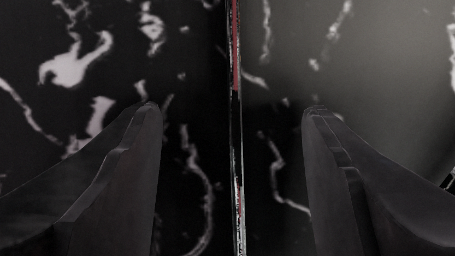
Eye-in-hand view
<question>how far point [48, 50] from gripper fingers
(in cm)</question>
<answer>5.4 centimeters</answer>
